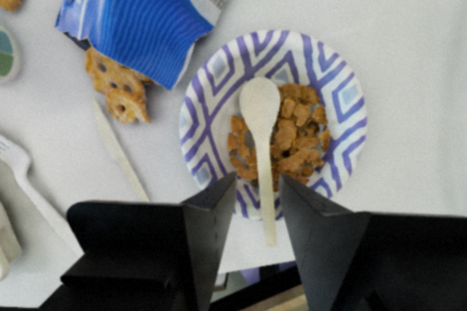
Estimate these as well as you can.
Would the gripper still be short of the white plastic fork at pixel (17, 161) after advancing 3 cm in the direction it points?
(1) Yes
(2) No
1
Along the gripper's forward direction, how far do the fingertips have left to the cream utensil at pixel (264, 102)?
(1) 9.9 cm
(2) 2.1 cm
(3) 5.9 cm
(4) 3.6 cm
3
For this frame, decide whether the end effector is aligned with the cream utensil at pixel (264, 102) to within 3 cm.
(1) No
(2) Yes
1
Looking at this frame, should the TCP go left to align with the bran flakes at pixel (299, 143)?
(1) Yes
(2) No
2
how far ahead of the gripper tips is the bran flakes at pixel (299, 143) along its axis
(1) 9.7 cm
(2) 4.9 cm
(3) 2.4 cm
(4) 19.5 cm
2
Compute the x-y correction (end-effector frame, no approach) needed to point the gripper at the point at (352, 44).
(1) right: 8.7 cm / up: 9.6 cm
(2) right: 8.7 cm / down: 9.6 cm
(3) left: 8.7 cm / down: 9.6 cm
(4) left: 8.7 cm / up: 9.6 cm
1
How should I move, left or right, to get my gripper in line with the white plastic fork at pixel (17, 161)?
(1) right
(2) left
2
